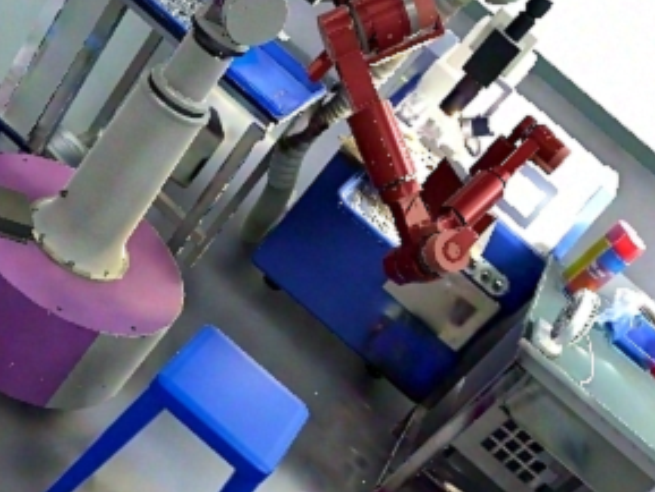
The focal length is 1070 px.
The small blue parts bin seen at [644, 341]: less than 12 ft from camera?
yes
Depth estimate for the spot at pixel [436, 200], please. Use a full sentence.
Along the camera's viewing axis, the spot at pixel [436, 200] is 6.7 ft out.
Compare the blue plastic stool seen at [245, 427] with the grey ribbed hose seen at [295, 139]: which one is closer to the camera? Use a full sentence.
Of the blue plastic stool seen at [245, 427] and the grey ribbed hose seen at [295, 139], the one in front from the camera's view is the blue plastic stool.
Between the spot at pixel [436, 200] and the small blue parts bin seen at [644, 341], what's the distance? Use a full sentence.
The real-world distance between the spot at pixel [436, 200] and the small blue parts bin seen at [644, 341] is approximately 3.5 ft.
